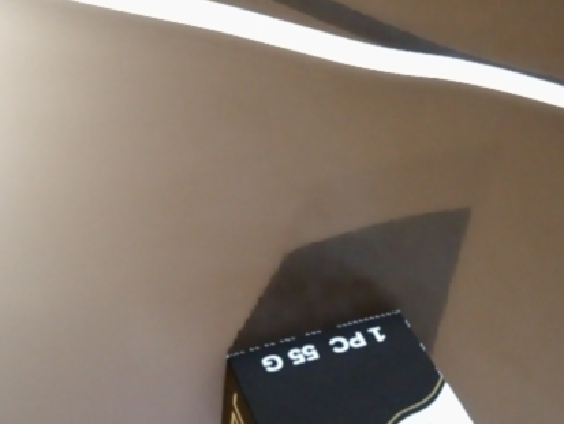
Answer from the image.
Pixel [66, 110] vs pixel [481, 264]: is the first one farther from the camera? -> No.
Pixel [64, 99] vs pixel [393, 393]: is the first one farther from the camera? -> No.
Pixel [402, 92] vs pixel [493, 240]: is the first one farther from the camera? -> No.
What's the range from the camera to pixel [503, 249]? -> About 7.8 inches.
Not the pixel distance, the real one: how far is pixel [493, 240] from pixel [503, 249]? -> Just about 0.2 inches.
